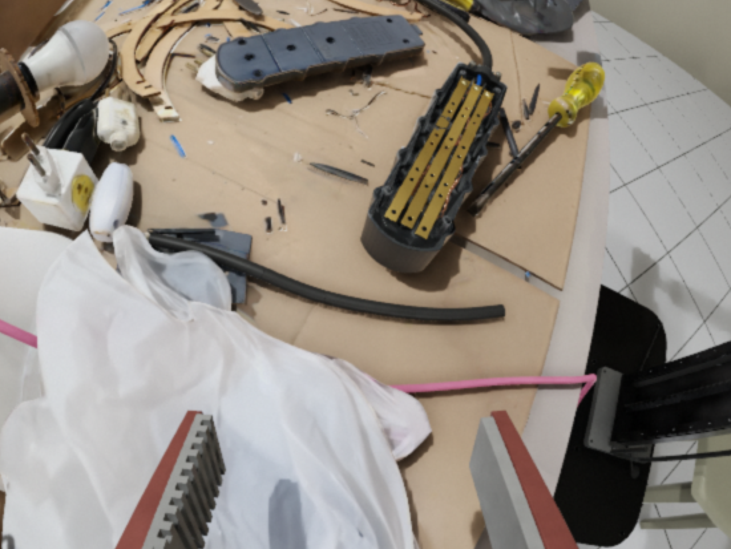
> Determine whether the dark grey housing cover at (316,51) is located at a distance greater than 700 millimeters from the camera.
no
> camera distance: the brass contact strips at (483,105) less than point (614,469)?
yes
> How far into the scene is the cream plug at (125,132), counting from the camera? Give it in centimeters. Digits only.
24.4
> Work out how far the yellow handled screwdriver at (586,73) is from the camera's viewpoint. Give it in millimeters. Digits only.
333
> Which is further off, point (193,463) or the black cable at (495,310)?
black cable at (495,310)
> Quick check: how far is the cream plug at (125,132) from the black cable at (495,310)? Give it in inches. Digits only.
10.6
